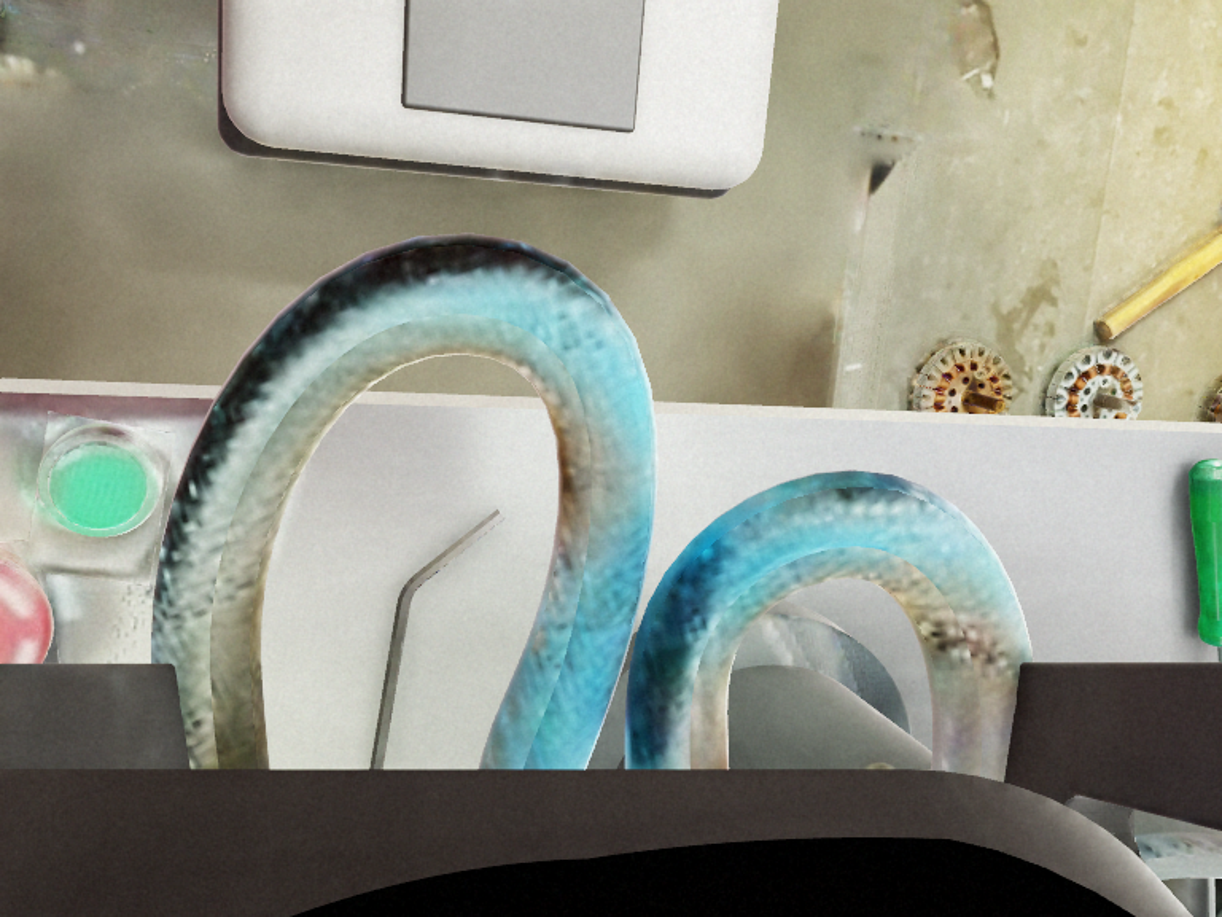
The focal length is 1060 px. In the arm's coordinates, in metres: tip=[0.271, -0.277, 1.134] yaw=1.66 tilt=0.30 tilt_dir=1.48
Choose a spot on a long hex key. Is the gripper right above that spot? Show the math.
Long hex key: pixel (492, 521)
Going straight down, the gripper lands at: (302, 253)
Error right in the picture ~ 0.030 m
Error up in the picture ~ -0.044 m
Picture right, in the arm's axes = (cos(yaw), sin(yaw)) = (cos(1.66), sin(1.66)) = (-0.089, 0.996)
Picture up, in the arm's axes = (-sin(yaw), cos(yaw)) = (-0.996, -0.089)
Move = error right * picture right + error up * picture up = 0.030 * (-0.089, 0.996) + (-0.044) * (-0.996, -0.089) = (0.041, 0.034) m
Target = tip + move = (0.271, -0.277) + (0.041, 0.034) = (0.312, -0.243) m
Length of the move = sqrt(0.041**2 + 0.034**2) = 0.053 m
Lined up (within 0.02 m)? 0.053 >= 0.02, so no
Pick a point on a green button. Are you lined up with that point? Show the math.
Green button: pixel (105, 483)
Going straight down, the gripper lands at: (302, 253)
Error right in the picture ~ -0.071 m
Error up in the picture ~ -0.022 m
Picture right, in the arm's axes = (cos(yaw), sin(yaw)) = (cos(1.66), sin(1.66)) = (-0.089, 0.996)
Picture up, in the arm's axes = (-sin(yaw), cos(yaw)) = (-0.996, -0.089)
Move = error right * picture right + error up * picture up = -0.071 * (-0.089, 0.996) + (-0.022) * (-0.996, -0.089) = (0.028, -0.069) m
Target = tip + move = (0.271, -0.277) + (0.028, -0.069) = (0.299, -0.346) m
Length of the move = sqrt(0.028**2 + (-0.069)**2) = 0.074 m
Lined up (within 0.02 m)? 0.074 >= 0.02, so no
